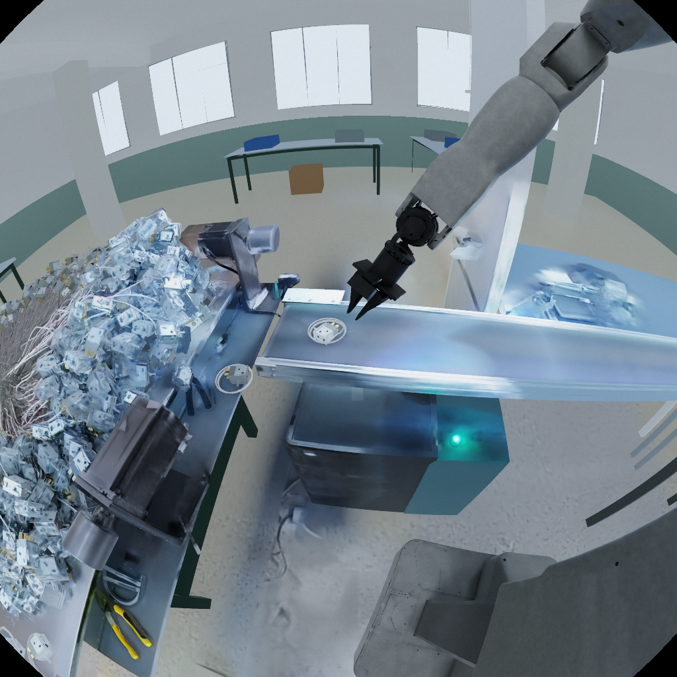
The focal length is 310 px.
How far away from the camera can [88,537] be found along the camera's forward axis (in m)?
0.24

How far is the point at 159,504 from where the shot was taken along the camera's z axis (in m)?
0.43

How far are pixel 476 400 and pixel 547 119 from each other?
756mm

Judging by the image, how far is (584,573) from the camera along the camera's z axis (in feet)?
0.49

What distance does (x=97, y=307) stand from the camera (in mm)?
457

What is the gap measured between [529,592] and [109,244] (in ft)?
2.82

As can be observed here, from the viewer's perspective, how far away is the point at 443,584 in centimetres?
68.4

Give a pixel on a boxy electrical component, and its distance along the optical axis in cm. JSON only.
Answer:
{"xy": [327, 335], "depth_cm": 66.7}

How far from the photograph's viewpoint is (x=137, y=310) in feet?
1.60

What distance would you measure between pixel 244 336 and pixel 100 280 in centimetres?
39.0

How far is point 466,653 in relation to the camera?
0.27 metres

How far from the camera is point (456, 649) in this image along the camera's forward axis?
1.010ft

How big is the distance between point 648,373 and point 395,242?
79.5 cm

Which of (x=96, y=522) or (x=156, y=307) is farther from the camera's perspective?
(x=156, y=307)

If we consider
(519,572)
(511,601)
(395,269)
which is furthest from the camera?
(519,572)

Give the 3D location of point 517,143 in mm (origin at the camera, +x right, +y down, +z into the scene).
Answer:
(260, -283, 332)

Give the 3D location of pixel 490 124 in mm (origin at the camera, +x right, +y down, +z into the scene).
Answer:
(220, -309, 333)

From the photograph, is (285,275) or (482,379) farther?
(285,275)

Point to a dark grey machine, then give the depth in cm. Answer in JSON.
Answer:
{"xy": [136, 461], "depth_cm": 32.1}
